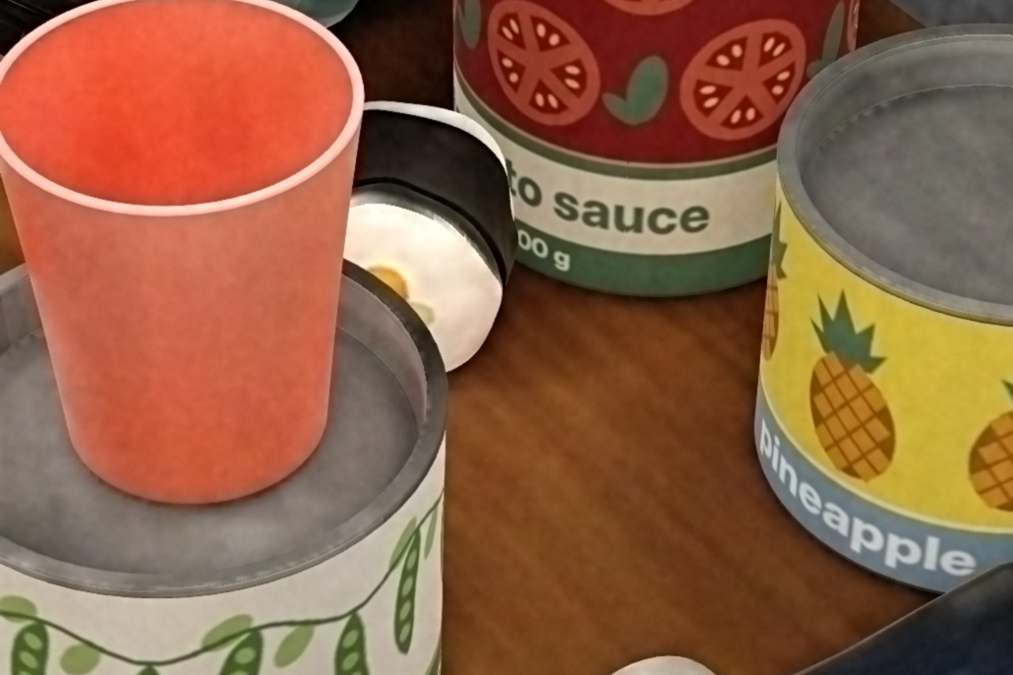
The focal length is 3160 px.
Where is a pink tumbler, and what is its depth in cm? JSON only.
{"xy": [190, 365], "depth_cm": 36.3}
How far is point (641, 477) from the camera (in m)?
0.454
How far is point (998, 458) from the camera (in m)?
0.420
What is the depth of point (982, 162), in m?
0.442
